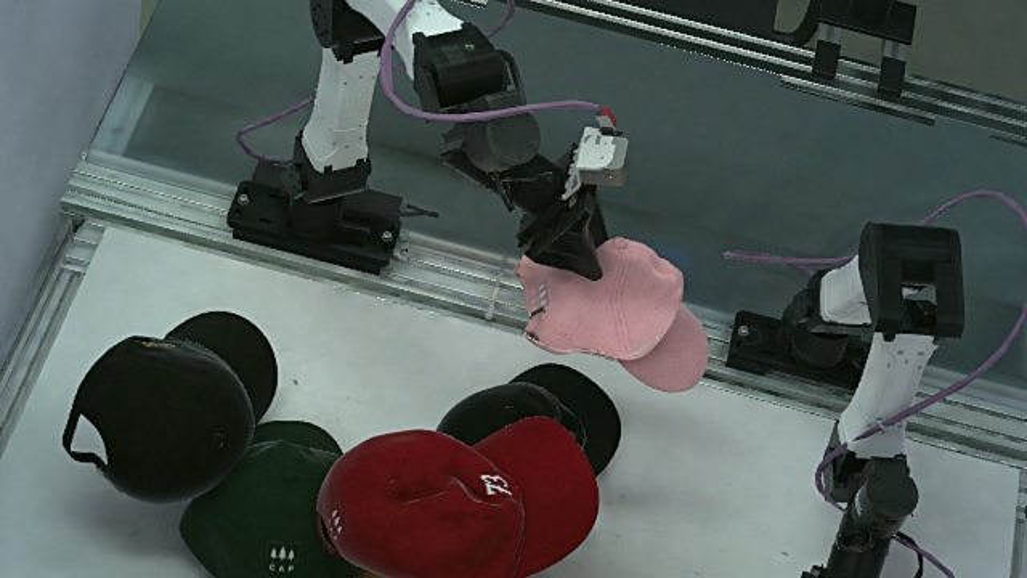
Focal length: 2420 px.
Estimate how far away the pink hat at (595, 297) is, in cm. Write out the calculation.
Real span ≈ 21.5 cm
Opposite edges: (513, 269), (705, 335)
Span in pixels = √((705 - 513)² + (335 - 269)²) = 203 px
Distance from the camera = focal length · real span / span in pixels = 2420 · 21.5 / 203 = 256.3 cm
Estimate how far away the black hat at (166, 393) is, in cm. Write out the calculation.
Real span ≈ 17.5 cm
Opposite edges: (106, 351), (247, 449)
Span in pixels = √((247 - 106)² + (449 - 351)²) = 172 px
Distance from the camera = focal length · real span / span in pixels = 2420 · 17.5 / 172 = 246.2 cm
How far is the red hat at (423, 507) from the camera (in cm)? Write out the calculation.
Real span ≈ 28.3 cm
Opposite edges: (316, 519), (598, 489)
Span in pixels = √((598 - 316)² + (519 - 489)²) = 284 px
Distance from the camera = focal length · real span / span in pixels = 2420 · 28.3 / 284 = 241.1 cm
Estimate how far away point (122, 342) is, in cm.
248.0
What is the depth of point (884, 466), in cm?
250.2
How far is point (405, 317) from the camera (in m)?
2.812
